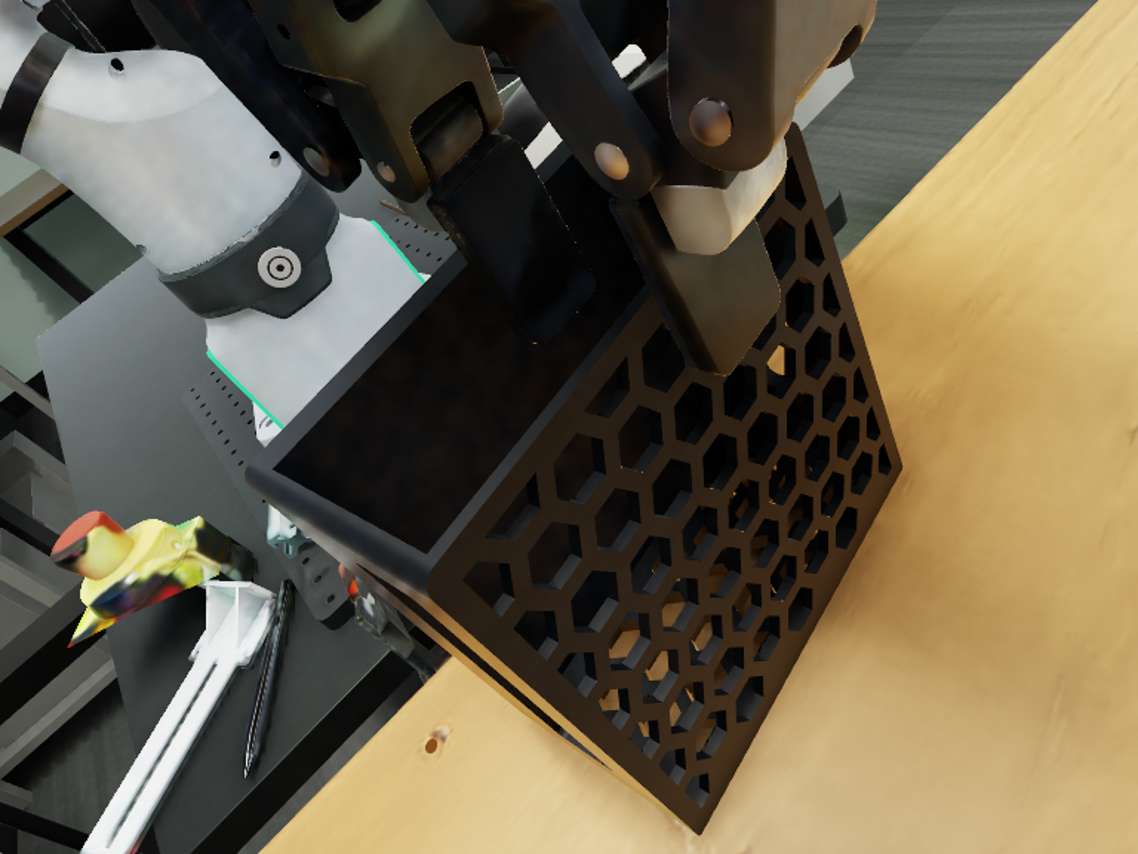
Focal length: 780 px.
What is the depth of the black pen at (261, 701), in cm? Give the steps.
Actual size ≈ 13.0 cm
Opposite edges: (245, 778), (288, 578)
Size in pixels = √((288 − 245)² + (778 − 578)²) = 205 px
Distance from the camera = focal length × actual size ÷ size in pixels = 780 × 13.0 ÷ 205 = 49.5 cm
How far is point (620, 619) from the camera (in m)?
0.172
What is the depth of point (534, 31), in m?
0.094
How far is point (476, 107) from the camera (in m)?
0.145
